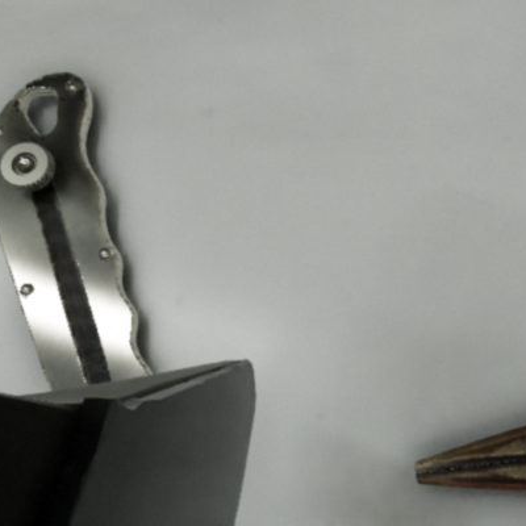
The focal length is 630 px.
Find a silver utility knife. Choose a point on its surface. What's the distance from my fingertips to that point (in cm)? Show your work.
Where the fingertips would meet: at (409, 349), depth ≈ 11.8 cm
Silver utility knife: at (34, 218), depth ≈ 18.6 cm
Forward = object depth - fingertip depth = 18.6 - 11.8 = 6.8 cm
Right of the fingertips ≈ -10.4 cm
Down from the fingertips ≈ -2.9 cm
Straight-line distance = √(forward² + right² + down²) = √(6.8² + (-10.4)² + (-2.9)²) = 12.8 cm
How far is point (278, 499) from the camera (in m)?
0.176
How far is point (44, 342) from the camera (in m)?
0.177
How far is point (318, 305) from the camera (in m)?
0.191
